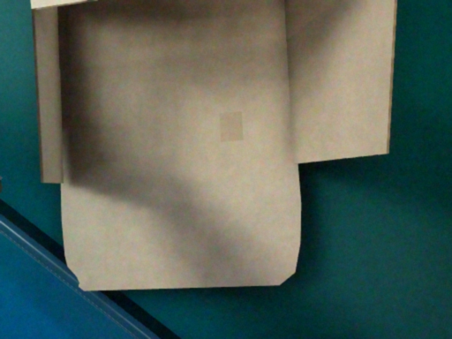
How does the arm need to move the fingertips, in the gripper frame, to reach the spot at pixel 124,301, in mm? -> 32 to the left, 55 down, 21 forward
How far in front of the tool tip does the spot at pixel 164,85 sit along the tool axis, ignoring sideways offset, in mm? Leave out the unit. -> 49
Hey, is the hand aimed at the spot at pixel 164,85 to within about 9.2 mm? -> No
